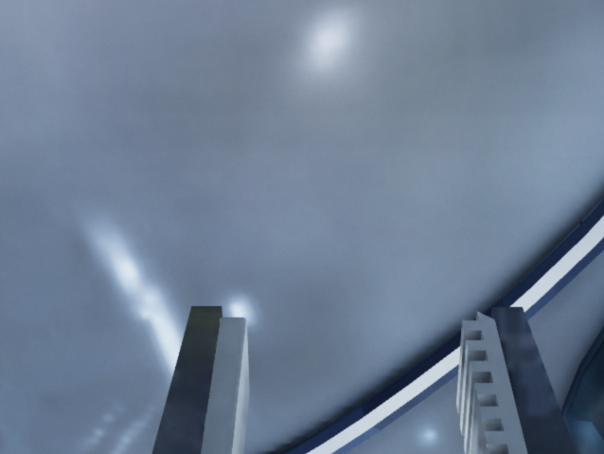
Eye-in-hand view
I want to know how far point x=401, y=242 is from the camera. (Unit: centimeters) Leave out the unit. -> 21.3
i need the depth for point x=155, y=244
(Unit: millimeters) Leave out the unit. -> 214
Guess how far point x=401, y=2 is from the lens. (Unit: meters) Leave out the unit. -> 0.190
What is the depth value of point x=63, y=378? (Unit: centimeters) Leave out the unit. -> 22.9
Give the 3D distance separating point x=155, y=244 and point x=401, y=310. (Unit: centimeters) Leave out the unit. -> 5.0
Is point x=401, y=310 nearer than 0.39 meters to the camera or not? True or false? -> true
